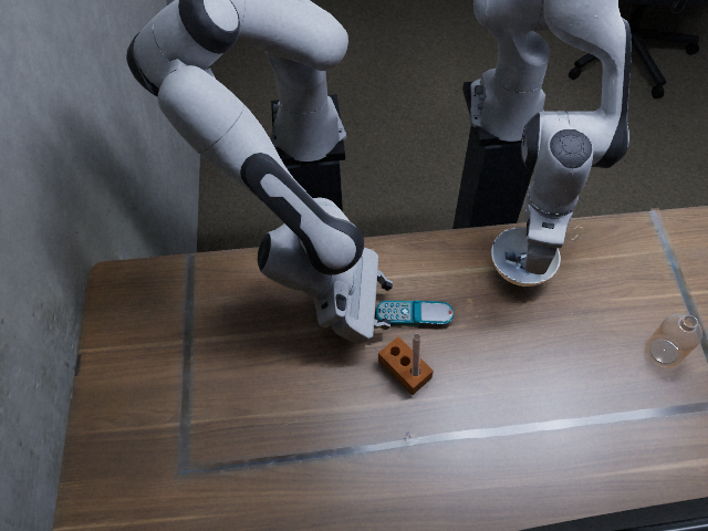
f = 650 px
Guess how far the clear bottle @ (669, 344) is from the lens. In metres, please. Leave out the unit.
1.20
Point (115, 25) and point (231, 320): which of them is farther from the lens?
point (115, 25)
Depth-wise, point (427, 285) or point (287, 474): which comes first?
point (287, 474)
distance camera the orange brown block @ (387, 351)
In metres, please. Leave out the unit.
1.26
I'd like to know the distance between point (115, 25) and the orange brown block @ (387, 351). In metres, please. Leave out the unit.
1.23
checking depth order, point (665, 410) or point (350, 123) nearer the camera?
point (665, 410)
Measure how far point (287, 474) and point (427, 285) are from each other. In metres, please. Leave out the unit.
0.48
